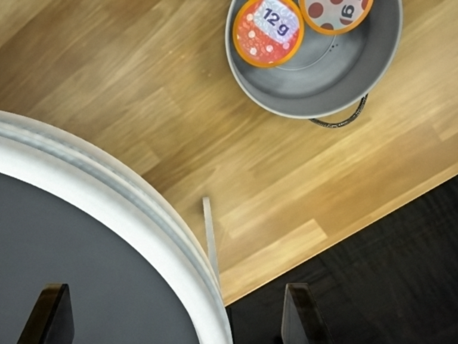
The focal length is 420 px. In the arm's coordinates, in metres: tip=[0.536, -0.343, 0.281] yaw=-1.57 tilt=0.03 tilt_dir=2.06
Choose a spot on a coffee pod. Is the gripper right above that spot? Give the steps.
Coffee pod: at (260, 43)
Where the gripper would land: (188, 111)
Error right in the image ≈ 0.052 m
Error up in the image ≈ 0.062 m
Image right, in the arm's axes = (cos(yaw), sin(yaw)) = (cos(-1.57), sin(-1.57)) = (0.001, -1.000)
Image up, in the arm's axes = (-sin(yaw), cos(yaw)) = (1.000, 0.001)
Move = error right × image right + error up × image up = 0.052 × (0.001, -1.000) + 0.062 × (1.000, 0.001) = (0.062, -0.052) m
Target = tip + move = (0.536, -0.343) + (0.062, -0.052) = (0.598, -0.395) m
Distance to move = √(0.062² + (-0.052)²) = 0.081 m
Lined up (within 0.02 m)? 0.081 ≥ 0.02, so no
